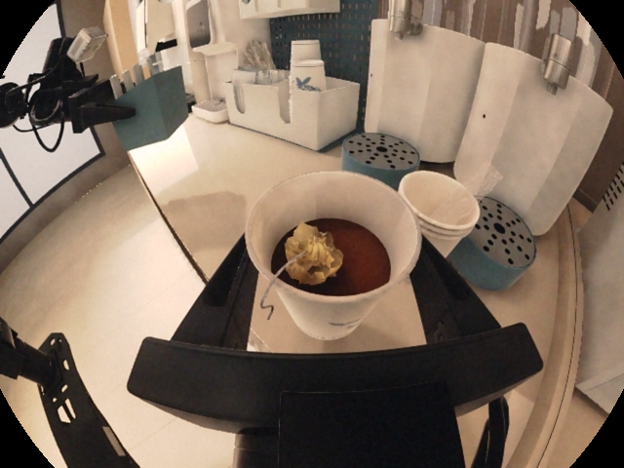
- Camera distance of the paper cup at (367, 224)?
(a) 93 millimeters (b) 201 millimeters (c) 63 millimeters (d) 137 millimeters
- (d)
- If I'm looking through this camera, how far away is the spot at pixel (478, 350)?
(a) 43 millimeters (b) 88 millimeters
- (a)
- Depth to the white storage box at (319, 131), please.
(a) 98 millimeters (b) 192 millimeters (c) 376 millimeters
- (c)
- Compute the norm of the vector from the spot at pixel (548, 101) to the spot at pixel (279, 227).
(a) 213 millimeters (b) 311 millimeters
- (b)
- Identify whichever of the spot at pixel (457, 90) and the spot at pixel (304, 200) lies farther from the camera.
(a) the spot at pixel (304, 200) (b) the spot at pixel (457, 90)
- (b)
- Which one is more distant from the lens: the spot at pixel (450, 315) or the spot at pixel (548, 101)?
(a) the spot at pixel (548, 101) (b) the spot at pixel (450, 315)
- (a)
